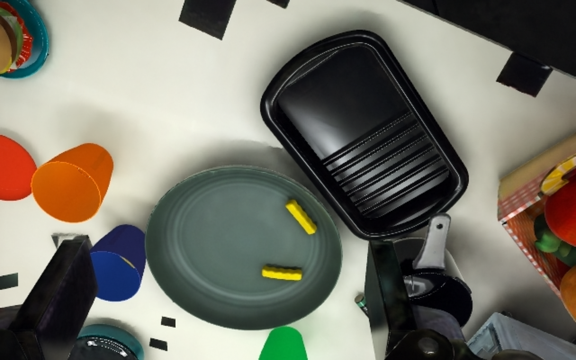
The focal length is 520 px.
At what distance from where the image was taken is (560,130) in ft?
1.946

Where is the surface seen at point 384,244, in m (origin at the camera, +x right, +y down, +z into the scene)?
(0.029, 0.019, 0.154)

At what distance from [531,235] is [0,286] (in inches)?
28.28

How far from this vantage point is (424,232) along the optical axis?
0.669 m

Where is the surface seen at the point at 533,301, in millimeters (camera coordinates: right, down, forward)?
(334, 165, 711)

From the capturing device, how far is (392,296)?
0.135 metres

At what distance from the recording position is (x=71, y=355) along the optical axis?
0.766 metres

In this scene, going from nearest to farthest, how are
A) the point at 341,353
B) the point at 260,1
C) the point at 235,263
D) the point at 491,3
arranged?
the point at 260,1 < the point at 235,263 < the point at 341,353 < the point at 491,3

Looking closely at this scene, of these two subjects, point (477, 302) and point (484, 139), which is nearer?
point (484, 139)

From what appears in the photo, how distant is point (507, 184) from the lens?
0.599 m

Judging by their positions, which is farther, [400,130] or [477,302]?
[477,302]

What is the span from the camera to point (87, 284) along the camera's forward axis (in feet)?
0.517

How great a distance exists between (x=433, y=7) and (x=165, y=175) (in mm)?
897

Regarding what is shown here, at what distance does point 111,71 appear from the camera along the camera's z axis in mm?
591

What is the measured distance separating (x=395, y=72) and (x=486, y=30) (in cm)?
87.3

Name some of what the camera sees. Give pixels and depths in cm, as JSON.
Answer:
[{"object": "black baking tray", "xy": [338, 135], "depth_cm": 60.8}, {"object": "grey round plate", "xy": [217, 247], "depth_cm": 68.8}, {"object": "orange cup", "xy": [55, 181], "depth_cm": 61.6}]

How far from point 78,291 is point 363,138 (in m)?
0.486

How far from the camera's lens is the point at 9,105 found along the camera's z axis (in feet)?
2.027
